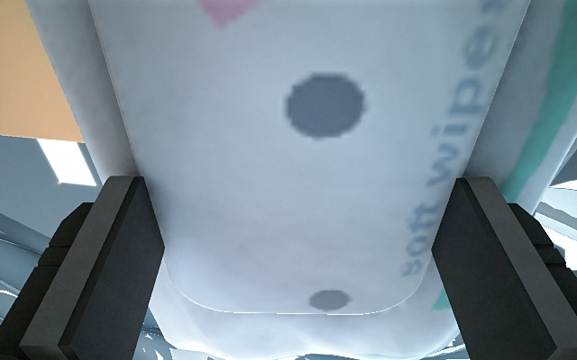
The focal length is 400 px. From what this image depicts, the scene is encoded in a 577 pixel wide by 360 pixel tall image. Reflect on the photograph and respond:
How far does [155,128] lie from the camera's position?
0.07 m

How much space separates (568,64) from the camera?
0.07 meters

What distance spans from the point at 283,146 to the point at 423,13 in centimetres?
3.1

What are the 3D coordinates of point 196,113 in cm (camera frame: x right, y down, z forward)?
(-1.6, -1.1, 6.9)

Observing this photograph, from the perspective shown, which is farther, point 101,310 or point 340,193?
point 340,193

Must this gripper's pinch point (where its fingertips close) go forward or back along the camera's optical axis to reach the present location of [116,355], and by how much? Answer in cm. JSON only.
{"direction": "back", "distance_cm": 2.0}

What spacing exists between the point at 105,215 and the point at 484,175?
0.07 metres

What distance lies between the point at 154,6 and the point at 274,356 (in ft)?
0.39

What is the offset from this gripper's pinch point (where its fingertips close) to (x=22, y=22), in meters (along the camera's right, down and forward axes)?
(-0.091, -0.059, 0.047)

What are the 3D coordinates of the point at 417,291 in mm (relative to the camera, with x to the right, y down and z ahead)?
(35, 30, 107)

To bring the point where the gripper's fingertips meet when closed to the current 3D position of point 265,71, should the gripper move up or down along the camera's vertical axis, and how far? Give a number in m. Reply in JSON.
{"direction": "up", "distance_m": 0.024}

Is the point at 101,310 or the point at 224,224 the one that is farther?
the point at 224,224

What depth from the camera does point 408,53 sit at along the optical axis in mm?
62

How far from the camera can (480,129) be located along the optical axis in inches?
2.91

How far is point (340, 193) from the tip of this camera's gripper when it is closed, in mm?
10

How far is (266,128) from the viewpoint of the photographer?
7.1 centimetres

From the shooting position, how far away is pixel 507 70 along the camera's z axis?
68 mm

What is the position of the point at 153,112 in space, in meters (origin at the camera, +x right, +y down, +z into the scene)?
(-0.023, -0.012, 0.069)

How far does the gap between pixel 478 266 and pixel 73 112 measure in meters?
0.08

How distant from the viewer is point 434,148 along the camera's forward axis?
73mm

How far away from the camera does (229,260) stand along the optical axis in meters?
0.10

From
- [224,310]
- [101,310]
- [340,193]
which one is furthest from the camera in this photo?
[224,310]

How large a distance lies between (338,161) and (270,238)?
1.00 inches

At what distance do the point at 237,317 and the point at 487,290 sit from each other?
0.07 metres

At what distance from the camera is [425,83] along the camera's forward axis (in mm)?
65

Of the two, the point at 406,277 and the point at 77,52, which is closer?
the point at 77,52

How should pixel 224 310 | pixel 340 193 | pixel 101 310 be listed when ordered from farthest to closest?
pixel 224 310 > pixel 340 193 > pixel 101 310
